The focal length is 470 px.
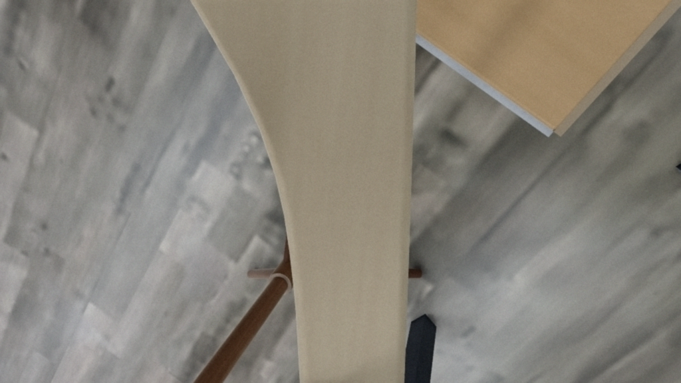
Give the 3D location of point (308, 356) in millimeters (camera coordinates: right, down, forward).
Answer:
(-5, 27, 78)

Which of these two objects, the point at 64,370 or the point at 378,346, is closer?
the point at 378,346

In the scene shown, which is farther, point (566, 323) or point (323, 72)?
point (566, 323)

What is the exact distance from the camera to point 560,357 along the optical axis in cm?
104.8

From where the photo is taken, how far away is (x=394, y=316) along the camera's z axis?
74 mm

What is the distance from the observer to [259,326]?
29.20 inches

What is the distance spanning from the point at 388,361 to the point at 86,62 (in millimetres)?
1222

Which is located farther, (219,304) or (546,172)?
(219,304)

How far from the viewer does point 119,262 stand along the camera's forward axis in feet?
4.204

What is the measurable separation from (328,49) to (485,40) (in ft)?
0.456

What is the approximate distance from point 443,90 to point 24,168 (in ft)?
3.581

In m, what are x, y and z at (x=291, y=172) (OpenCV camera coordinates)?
(-0.007, -0.003, 0.067)

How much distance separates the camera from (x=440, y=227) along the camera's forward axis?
3.330ft

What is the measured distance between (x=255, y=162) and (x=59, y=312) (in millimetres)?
839

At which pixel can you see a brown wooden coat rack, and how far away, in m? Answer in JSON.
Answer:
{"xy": [251, 321], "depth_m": 0.733}

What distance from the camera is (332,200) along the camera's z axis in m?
0.068

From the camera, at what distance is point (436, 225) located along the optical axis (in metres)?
1.016

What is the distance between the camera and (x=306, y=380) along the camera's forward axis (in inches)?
3.13
